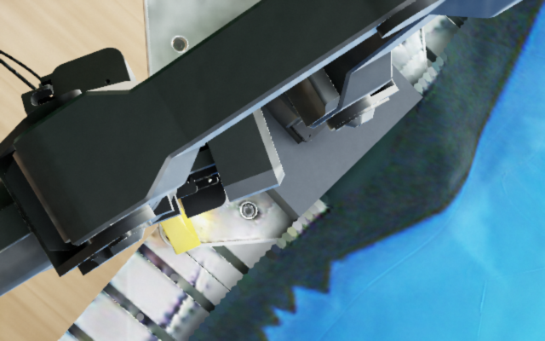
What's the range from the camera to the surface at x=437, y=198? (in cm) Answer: 98.3 centimetres.
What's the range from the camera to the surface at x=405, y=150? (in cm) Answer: 98.1 centimetres.
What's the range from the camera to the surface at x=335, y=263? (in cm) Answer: 96.5 centimetres.
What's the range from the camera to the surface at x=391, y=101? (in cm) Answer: 96.7 centimetres.
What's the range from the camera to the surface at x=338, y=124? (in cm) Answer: 82.0 centimetres.
